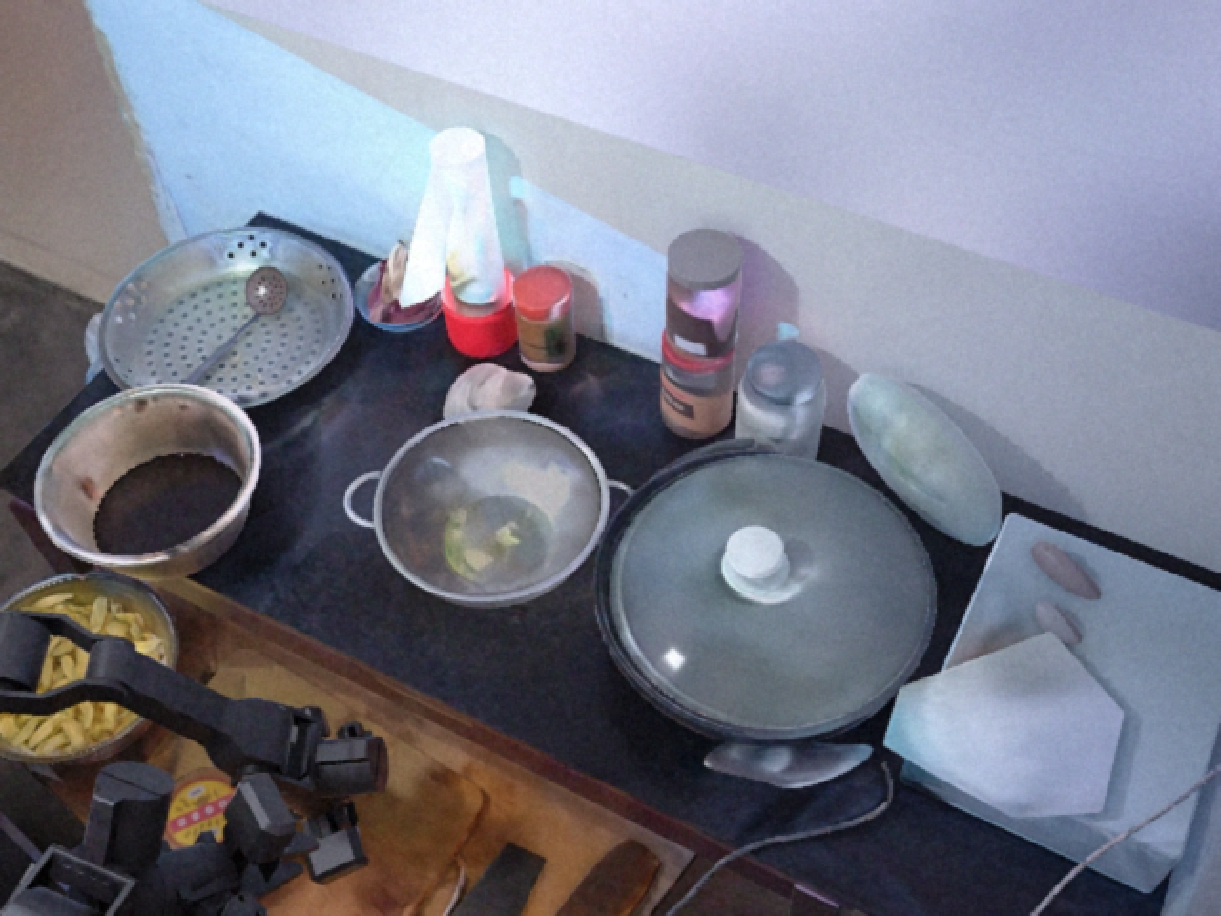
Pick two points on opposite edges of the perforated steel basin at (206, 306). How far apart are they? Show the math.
True size ~ 31.3 cm
Edge pixels: (110, 295), (348, 333)
Apparent size = sqrt((348 - 110)**2 + (333 - 295)**2) = 241 px
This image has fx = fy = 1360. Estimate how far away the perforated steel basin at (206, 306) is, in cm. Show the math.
Distance = focal length * true size / apparent size = 1360 * 31.3 / 241 = 176.6 cm
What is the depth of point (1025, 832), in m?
1.299
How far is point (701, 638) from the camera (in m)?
1.314
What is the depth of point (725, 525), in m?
1.379
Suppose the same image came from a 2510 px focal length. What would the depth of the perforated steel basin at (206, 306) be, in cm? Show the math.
Distance = focal length * true size / apparent size = 2510 * 31.3 / 241 = 326.0 cm
